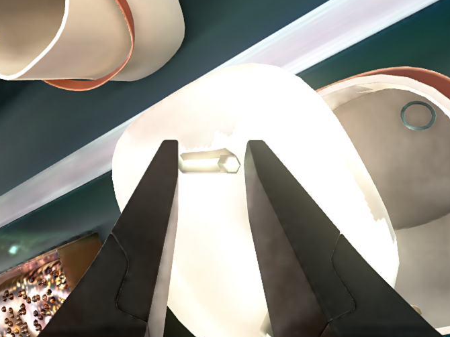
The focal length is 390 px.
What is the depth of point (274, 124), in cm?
11.8
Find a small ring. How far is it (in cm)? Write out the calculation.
Pixel: (422, 128)
Opposite edges: (418, 100), (418, 130)
Size in the image = 130 - 100 = 30 px
Actual size: about 2.0 cm
Distance = focal length * actual size / size in the image = 390 * 2.0 / 30 = 26.0 cm
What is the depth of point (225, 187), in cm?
12.0
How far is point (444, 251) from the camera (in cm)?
20.7
